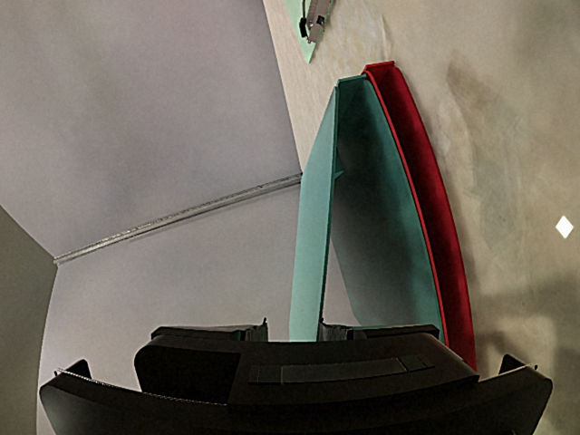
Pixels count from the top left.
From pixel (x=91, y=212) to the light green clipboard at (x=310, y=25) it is 80cm.
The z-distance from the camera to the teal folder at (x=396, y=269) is 18cm.
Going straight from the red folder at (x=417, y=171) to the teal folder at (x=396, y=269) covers 7cm.
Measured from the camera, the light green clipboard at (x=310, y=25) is 23cm away.
